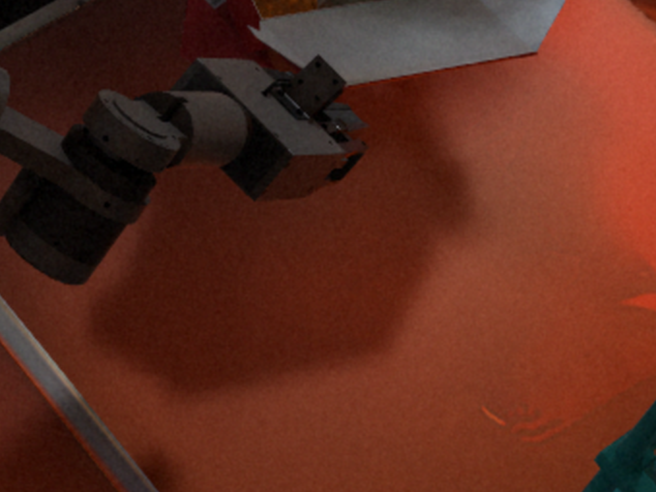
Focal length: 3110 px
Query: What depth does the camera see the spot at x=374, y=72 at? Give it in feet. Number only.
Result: 7.2
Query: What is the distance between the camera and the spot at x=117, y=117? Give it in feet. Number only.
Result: 5.8
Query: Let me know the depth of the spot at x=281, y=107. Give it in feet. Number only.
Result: 6.5
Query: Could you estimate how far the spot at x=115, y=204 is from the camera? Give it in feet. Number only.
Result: 5.9
